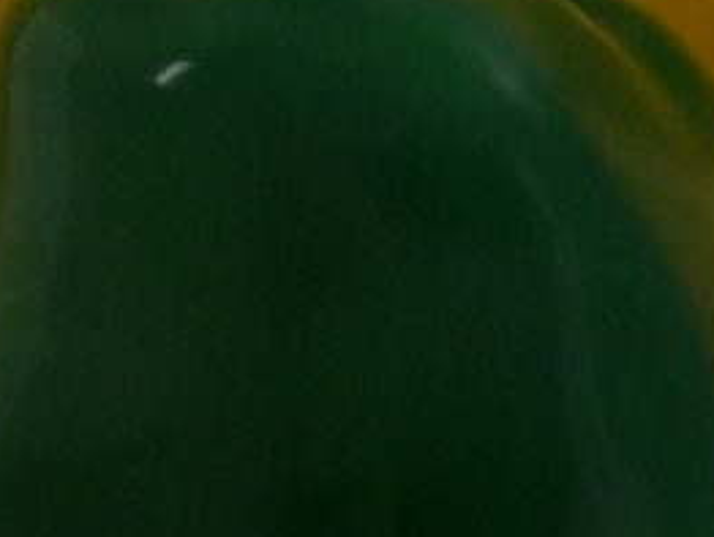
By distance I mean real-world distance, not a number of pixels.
| pixel (570,353) / pixel (192,530) distance | 2.5 centimetres |
| pixel (401,260) / pixel (434,28) distance | 1.4 centimetres |
| pixel (336,429) / pixel (306,385) distance | 0.3 centimetres |
| lens-to-pixel (434,28) distance | 12.3 centimetres |
| depth to pixel (192,530) | 12.2 centimetres |
| camera range to pixel (336,429) | 12.0 centimetres |
| lens-to-pixel (401,260) distance | 12.2 centimetres |
| camera-to-pixel (200,331) distance | 12.3 centimetres |
